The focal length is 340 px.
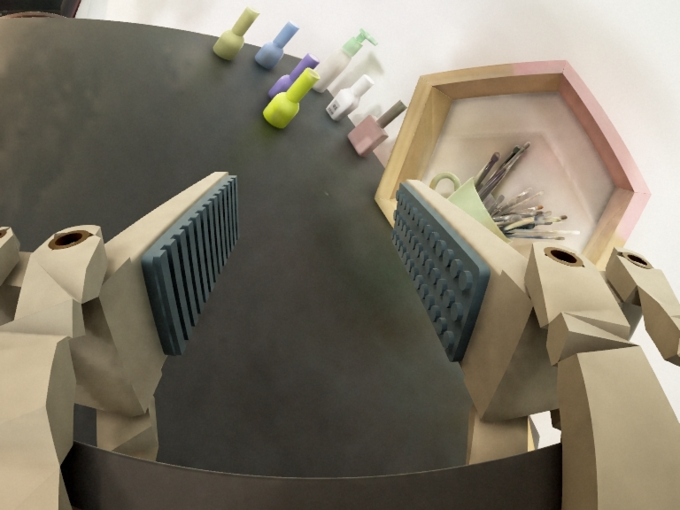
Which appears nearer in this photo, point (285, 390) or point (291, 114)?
point (285, 390)

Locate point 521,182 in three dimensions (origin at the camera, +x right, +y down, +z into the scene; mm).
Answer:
(231, -92, 383)

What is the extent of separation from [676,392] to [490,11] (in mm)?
607

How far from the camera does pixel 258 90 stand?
1.143 feet

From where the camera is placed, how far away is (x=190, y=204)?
0.064 metres

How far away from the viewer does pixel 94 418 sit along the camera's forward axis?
116 mm

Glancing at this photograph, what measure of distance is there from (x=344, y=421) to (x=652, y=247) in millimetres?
417

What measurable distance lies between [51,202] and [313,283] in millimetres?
195

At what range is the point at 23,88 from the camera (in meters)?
0.146

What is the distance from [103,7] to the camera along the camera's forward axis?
0.930m

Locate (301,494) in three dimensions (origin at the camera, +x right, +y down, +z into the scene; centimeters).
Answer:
(-0.2, 1.4, 1.6)

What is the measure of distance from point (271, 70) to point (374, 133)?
6.37 inches

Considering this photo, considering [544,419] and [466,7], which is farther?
[544,419]

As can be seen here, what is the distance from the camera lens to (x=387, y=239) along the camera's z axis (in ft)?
1.227

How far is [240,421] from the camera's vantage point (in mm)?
167

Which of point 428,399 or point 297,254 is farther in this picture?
point 428,399

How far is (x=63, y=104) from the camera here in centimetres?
16.9
